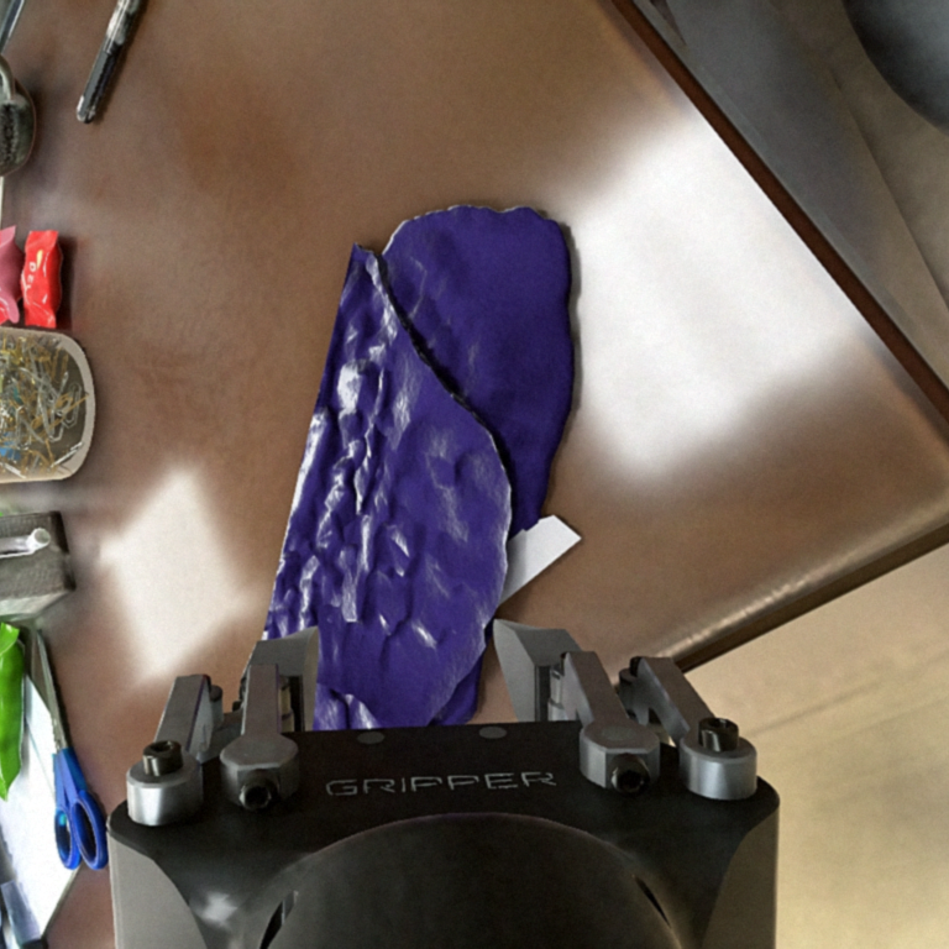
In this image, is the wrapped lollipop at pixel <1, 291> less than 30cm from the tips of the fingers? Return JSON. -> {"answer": false}
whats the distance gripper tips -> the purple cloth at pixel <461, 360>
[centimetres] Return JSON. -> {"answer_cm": 11.0}
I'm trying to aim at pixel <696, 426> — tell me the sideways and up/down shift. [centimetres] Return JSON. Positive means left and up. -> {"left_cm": -8.8, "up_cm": 5.4}
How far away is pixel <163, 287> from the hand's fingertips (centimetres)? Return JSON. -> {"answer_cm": 28.1}
